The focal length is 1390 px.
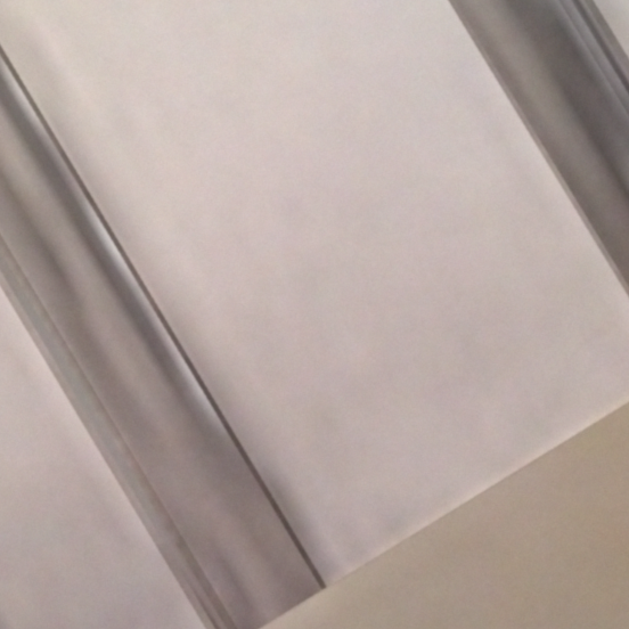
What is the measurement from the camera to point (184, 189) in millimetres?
106

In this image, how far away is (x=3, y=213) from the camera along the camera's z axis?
0.387 feet

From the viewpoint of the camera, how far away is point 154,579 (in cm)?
10.5

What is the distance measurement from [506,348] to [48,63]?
41 mm

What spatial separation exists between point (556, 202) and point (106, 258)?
0.125ft

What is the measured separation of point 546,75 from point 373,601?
46 mm

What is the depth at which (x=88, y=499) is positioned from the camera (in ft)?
0.346

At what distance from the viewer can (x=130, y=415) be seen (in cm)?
11.7

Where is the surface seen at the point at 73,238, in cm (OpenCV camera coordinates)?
(-2.0, -0.6, 11.8)

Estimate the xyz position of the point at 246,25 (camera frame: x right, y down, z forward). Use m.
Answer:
(-0.005, -0.022, 0.106)

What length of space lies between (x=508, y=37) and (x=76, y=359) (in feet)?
0.148

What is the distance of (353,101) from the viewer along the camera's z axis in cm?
10.5

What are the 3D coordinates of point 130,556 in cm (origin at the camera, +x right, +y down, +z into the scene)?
(-1.4, 1.8, 10.5)

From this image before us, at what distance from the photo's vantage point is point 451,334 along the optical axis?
10.4 centimetres

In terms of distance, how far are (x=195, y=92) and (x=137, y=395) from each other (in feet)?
0.088

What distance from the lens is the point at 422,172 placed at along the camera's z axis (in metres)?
0.104

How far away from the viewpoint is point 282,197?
0.105 m
